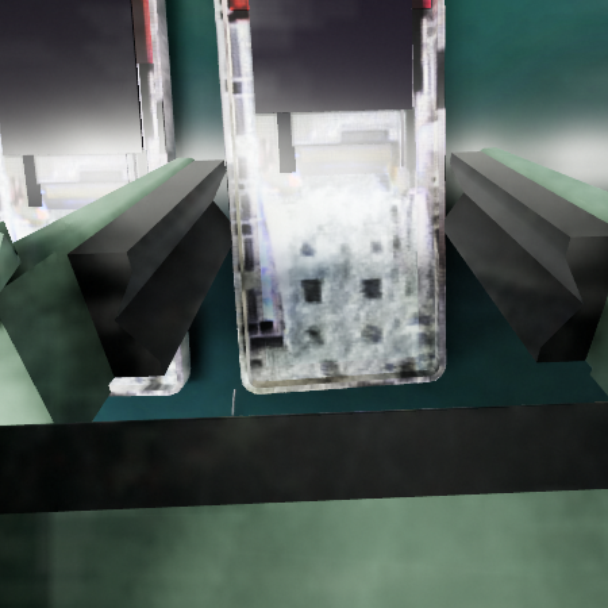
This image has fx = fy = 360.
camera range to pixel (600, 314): 4.9cm
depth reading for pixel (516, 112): 9.9cm
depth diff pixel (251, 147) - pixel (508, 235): 2.4cm
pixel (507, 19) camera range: 9.0cm
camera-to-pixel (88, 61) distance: 9.8cm
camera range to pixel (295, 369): 11.0cm
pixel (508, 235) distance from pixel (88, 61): 12.1cm
